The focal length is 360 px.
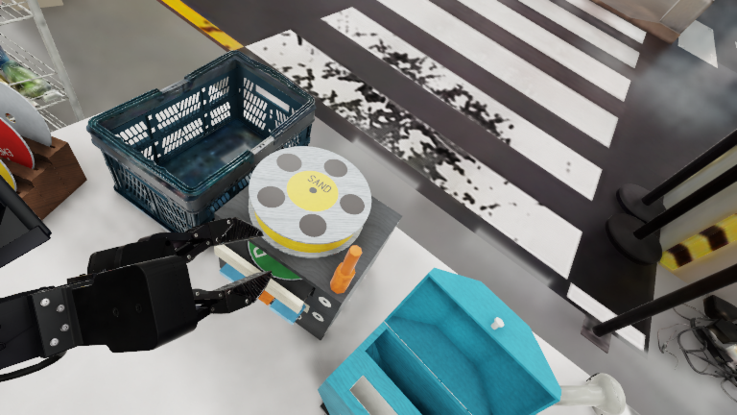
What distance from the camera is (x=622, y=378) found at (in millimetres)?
1586

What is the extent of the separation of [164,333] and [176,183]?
344mm

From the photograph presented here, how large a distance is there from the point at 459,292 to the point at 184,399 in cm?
39.7

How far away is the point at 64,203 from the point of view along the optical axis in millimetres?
602

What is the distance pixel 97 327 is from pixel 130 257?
0.264ft

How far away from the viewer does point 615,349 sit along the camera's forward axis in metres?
1.669

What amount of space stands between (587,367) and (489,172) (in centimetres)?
111.0

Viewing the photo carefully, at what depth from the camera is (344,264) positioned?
1.368ft

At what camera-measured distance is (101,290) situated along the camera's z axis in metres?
0.215

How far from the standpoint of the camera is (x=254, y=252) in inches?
19.48

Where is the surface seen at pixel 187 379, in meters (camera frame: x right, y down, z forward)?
(-0.253, 0.241, 0.504)

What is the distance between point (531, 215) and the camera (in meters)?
2.045

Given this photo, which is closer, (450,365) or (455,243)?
(450,365)

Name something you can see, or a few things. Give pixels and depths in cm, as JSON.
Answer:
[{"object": "yellow reel", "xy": [337, 204], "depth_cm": 50.0}, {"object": "dark plastic crate", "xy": [190, 168], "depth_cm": 70.3}, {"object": "wire rack", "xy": [68, 89], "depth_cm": 111.9}]

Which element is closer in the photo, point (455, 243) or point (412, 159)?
point (455, 243)

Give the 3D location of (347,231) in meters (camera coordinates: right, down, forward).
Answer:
(-0.027, 0.031, 0.478)

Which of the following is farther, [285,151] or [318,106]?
[318,106]

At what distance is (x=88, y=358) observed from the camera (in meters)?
0.488
